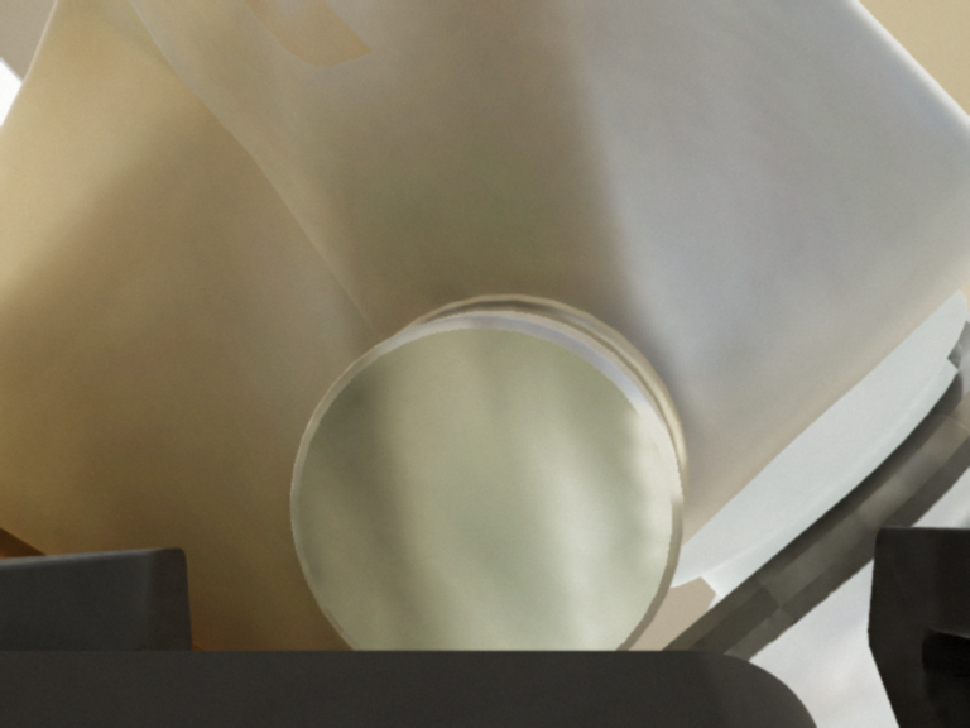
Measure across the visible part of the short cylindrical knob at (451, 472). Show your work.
Real span ≈ 4.9 cm
Edge pixels: (293, 472), (688, 472)
Span in the image = 688 - 293 = 395 px
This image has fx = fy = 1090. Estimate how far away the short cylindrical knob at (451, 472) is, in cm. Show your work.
Distance = focal length · real span / span in the image = 1090 · 4.9 / 395 = 13.5 cm
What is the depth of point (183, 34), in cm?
16.4
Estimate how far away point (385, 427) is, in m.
0.135
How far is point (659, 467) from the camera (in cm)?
13.1
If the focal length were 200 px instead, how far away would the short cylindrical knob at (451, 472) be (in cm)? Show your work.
Distance = focal length · real span / span in the image = 200 · 4.9 / 395 = 2.5 cm
